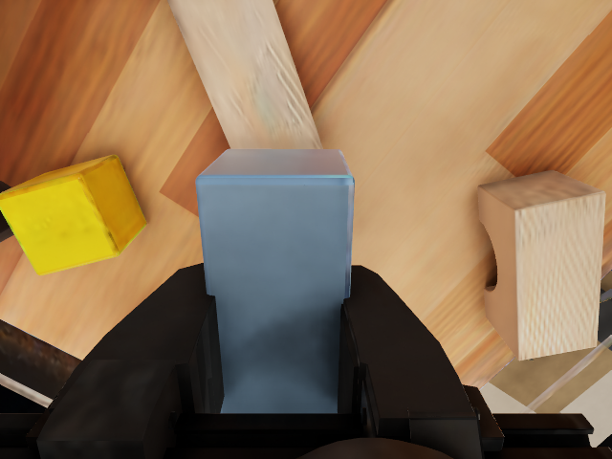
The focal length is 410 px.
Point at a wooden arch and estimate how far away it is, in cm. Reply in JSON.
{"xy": [525, 229], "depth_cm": 13.2}
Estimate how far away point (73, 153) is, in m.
0.149
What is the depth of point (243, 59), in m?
0.125
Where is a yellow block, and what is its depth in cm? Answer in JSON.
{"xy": [93, 194], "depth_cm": 12.7}
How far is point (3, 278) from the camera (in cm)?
16.7
